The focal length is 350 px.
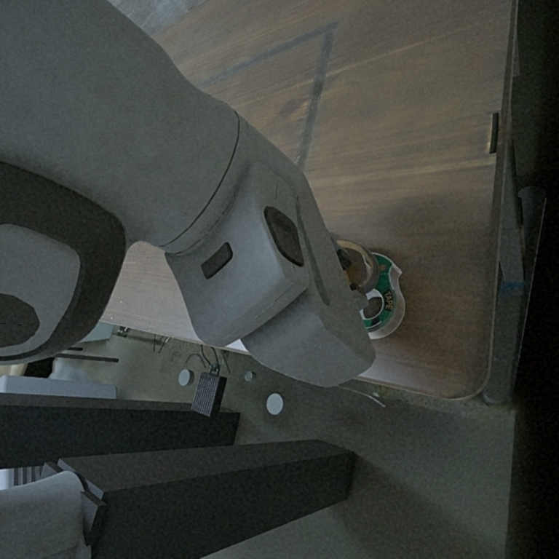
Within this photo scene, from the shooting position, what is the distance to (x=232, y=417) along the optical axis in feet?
4.622

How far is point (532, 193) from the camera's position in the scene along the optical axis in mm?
1064

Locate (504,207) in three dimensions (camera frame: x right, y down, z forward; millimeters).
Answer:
(427, -136, 672)

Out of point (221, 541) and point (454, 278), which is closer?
point (454, 278)

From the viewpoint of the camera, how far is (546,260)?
101.8 cm

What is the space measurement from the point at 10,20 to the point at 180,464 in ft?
2.327

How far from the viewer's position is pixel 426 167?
0.361 metres

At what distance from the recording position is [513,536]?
2.873 feet

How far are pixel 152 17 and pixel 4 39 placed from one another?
3.222ft

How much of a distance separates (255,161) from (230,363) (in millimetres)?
1463

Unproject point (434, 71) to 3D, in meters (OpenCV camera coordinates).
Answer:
(0.172, -0.230, 0.392)

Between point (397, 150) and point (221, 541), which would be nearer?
point (397, 150)

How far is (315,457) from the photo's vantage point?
0.955 metres

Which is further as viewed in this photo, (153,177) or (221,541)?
(221,541)

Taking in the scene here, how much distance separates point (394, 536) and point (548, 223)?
1.015m

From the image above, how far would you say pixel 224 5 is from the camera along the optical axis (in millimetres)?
738

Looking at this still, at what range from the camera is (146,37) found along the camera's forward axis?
150 millimetres
